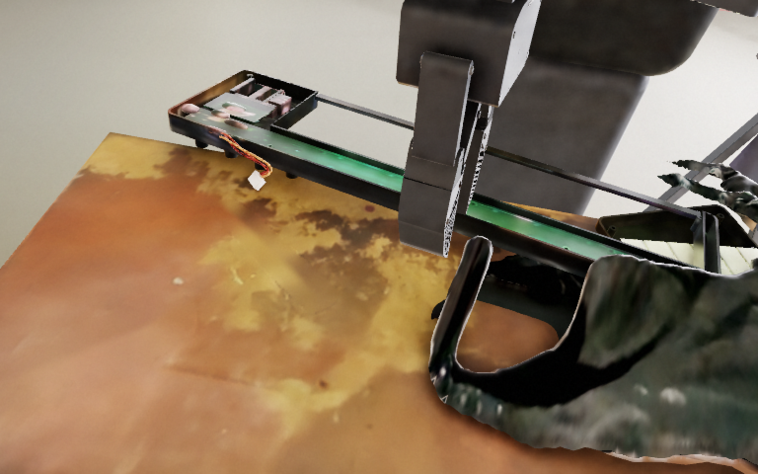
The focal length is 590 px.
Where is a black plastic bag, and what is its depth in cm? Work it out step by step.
Pixel: (689, 350)
Opposite edges: (590, 448), (605, 255)
Size in pixels = √((605 − 590)² + (448 − 255)²) = 194 px
Real size ≈ 12.5 cm
Depth = focal length × real size / size in pixels = 590 × 12.5 / 194 = 38.0 cm
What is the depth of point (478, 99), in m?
0.286
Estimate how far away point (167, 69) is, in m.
1.938
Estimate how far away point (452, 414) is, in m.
0.387
